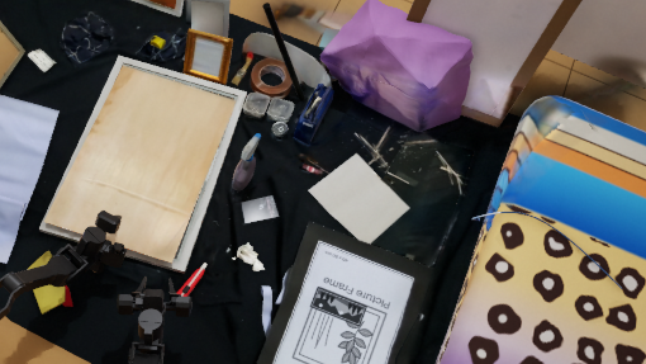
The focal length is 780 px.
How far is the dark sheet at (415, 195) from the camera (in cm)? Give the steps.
Actual span ≈ 21.4 cm
Endpoints: (389, 187), (454, 209)
Apparent span = √((454 - 389)² + (209 - 187)²) = 69 px
Depth = focal length × actual span / apparent span = 780 × 21.4 / 69 = 241.9 cm
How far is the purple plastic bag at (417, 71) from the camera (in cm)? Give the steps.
Actual span ≈ 45.8 cm
Endpoints: (338, 33), (466, 96)
Apparent span = √((466 - 338)² + (96 - 33)²) = 143 px
Depth = focal length × actual span / apparent span = 780 × 45.8 / 143 = 249.8 cm
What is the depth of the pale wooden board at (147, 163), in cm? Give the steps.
Actual span ≈ 38.2 cm
Endpoints: (86, 139), (202, 186)
Apparent span = √((202 - 86)² + (186 - 139)²) = 125 px
Depth = focal length × actual span / apparent span = 780 × 38.2 / 125 = 238.4 cm
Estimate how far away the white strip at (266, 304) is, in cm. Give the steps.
Actual span ≈ 13.8 cm
Endpoints: (266, 286), (266, 337)
Apparent span = 337 - 286 = 51 px
Depth = focal length × actual span / apparent span = 780 × 13.8 / 51 = 211.1 cm
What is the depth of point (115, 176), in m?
2.307
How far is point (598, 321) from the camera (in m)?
2.074
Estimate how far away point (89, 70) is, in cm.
250.2
